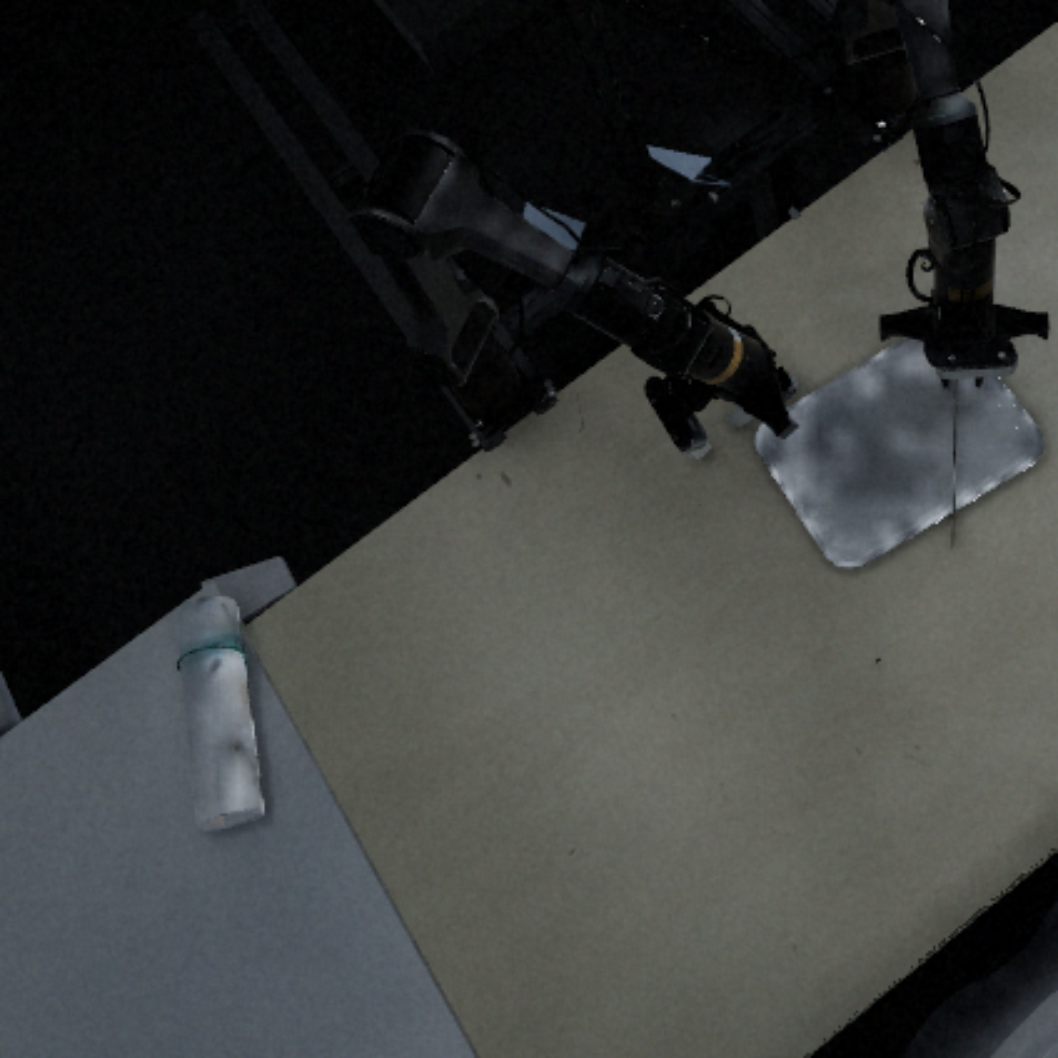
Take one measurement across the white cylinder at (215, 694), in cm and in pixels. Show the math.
Real size ≈ 24.2 cm
Opposite edges: (204, 596), (231, 827)
Size in the image = sqrt((231 - 204)^2 + (827 - 596)^2) = 233 px
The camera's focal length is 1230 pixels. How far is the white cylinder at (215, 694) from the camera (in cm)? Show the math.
Depth = focal length * real size / size in the image = 1230 * 24.2 / 233 = 127.8 cm
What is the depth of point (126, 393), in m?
2.48
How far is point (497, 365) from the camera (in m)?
1.34
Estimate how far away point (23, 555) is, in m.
2.38
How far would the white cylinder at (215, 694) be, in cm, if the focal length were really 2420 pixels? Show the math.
Depth = focal length * real size / size in the image = 2420 * 24.2 / 233 = 251.3 cm
